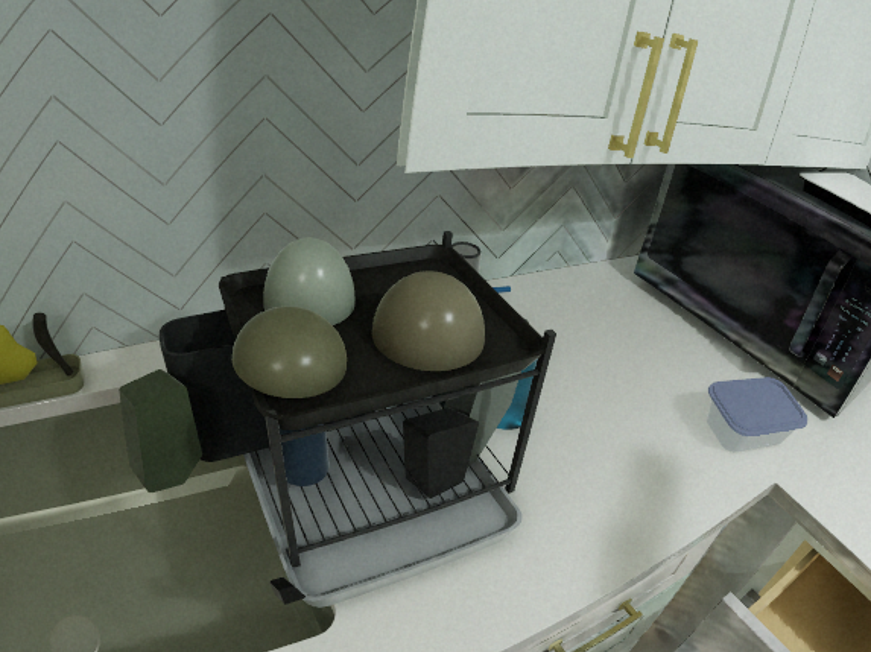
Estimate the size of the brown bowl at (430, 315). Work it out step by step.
Physical size ≈ 10.3 cm
Opposite edges: (373, 320), (483, 320)
Size in the image = 483 - 373 = 110 px
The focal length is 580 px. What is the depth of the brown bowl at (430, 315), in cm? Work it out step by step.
Distance = focal length * physical size / size in the image = 580 * 10.3 / 110 = 54.3 cm
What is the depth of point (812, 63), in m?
0.81
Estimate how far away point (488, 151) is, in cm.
57.4
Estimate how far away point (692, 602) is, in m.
1.01
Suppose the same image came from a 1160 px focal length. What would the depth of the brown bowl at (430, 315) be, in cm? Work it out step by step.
Distance = focal length * physical size / size in the image = 1160 * 10.3 / 110 = 108.6 cm
